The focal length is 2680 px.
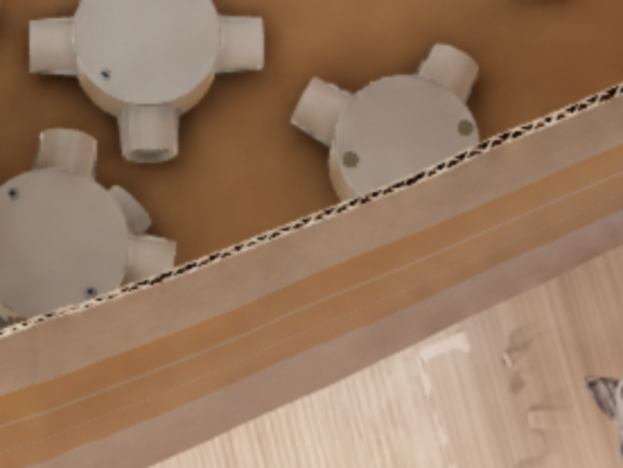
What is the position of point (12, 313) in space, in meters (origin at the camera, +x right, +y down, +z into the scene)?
(-0.119, 0.031, 1.078)

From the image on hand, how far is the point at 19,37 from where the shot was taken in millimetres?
1162

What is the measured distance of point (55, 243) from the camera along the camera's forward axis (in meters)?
1.08

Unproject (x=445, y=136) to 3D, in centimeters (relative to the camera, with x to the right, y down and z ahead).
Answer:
(5.7, -4.1, 113.6)

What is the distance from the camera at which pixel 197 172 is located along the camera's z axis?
115.3cm

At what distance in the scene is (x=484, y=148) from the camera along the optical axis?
2.699ft

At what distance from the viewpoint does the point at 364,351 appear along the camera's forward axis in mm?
1090

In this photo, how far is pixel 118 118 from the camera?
1141 mm

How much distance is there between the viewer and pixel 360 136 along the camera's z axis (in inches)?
44.60

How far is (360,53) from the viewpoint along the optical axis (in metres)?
1.17

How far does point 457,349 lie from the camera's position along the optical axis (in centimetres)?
130.0
